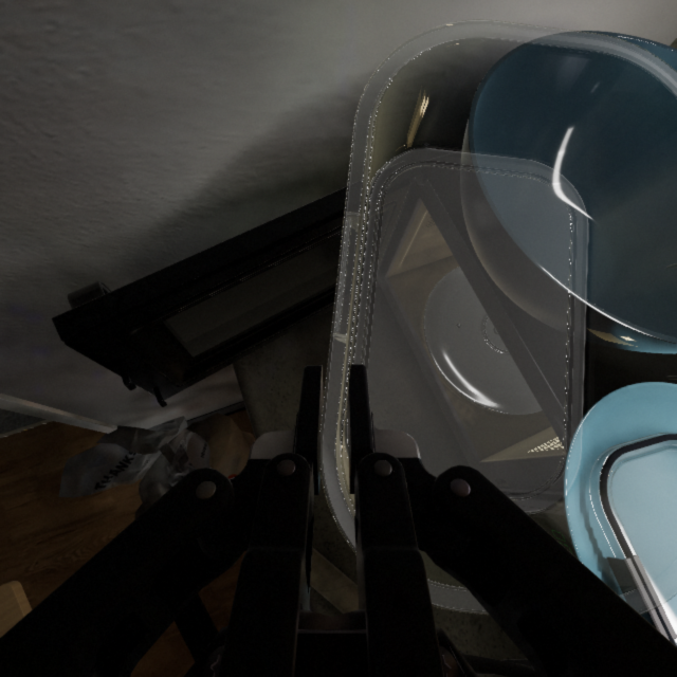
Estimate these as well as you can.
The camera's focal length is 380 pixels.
Of the point at column 52, row 654 and the plastic bag at pixel column 107, row 467, which lies nearer to the camera? -> the point at column 52, row 654
What's the camera's distance to the point at column 159, row 552 in cm? -> approx. 7.9 centimetres
Compare the depth of the point at column 603, row 608 and the point at column 272, row 408. Which is farther? -> the point at column 272, row 408
